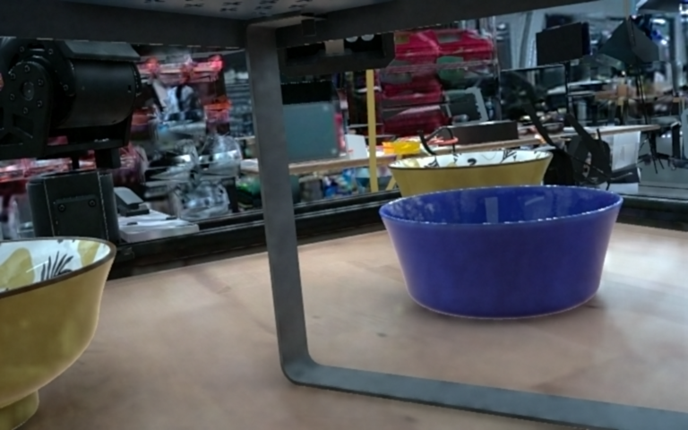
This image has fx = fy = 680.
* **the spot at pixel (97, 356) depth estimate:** 307 mm
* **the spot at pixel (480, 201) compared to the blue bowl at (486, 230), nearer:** the blue bowl at (486, 230)
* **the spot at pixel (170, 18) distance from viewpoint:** 210 mm
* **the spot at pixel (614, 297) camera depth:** 328 mm
